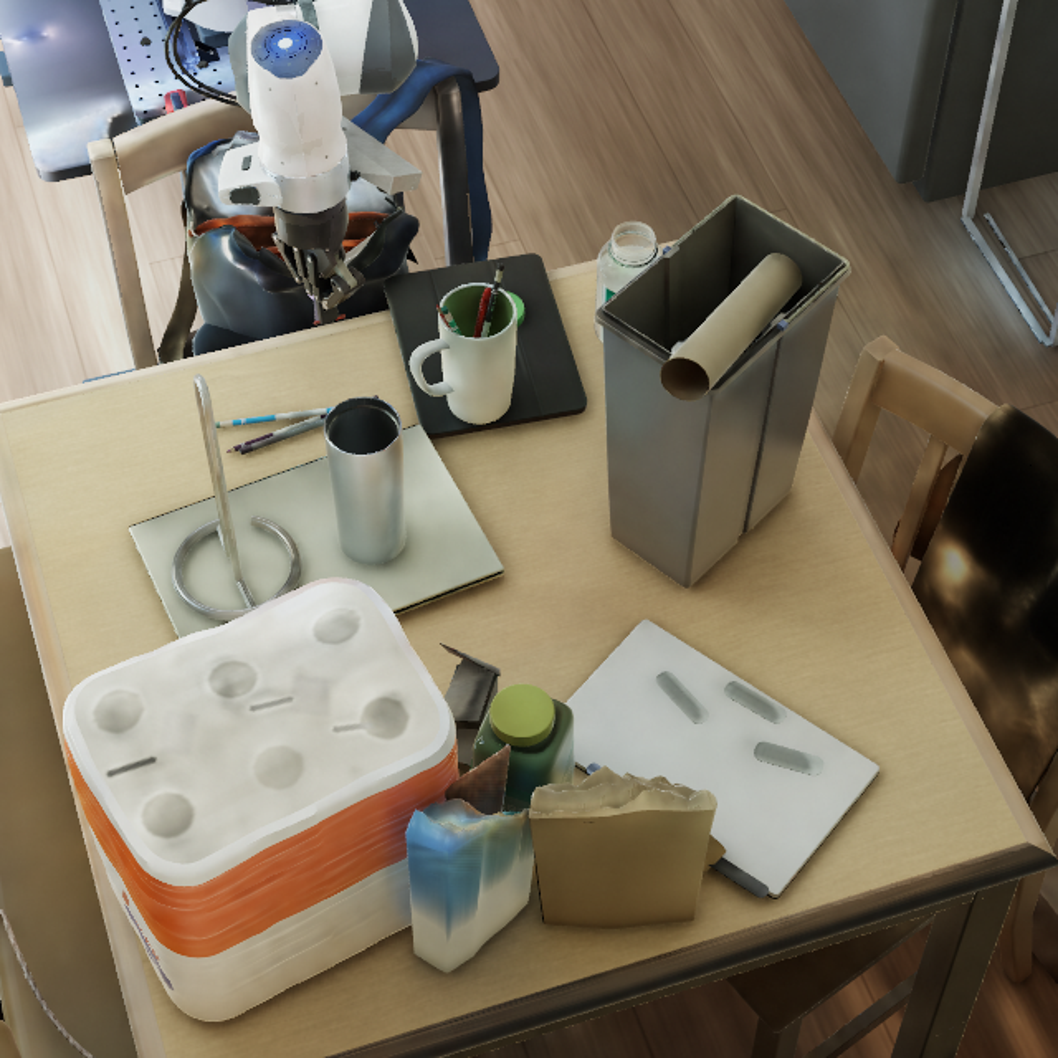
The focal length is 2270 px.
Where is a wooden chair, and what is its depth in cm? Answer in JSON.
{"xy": [911, 392], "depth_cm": 252.3}
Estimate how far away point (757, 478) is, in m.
2.413
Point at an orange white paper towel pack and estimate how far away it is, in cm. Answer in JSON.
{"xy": [303, 716], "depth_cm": 200.1}
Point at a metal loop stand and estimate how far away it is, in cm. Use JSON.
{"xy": [227, 543], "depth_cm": 241.3}
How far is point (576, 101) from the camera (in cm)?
405.6
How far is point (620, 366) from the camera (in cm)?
224.7
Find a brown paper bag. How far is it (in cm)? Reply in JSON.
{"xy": [663, 845], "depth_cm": 207.5}
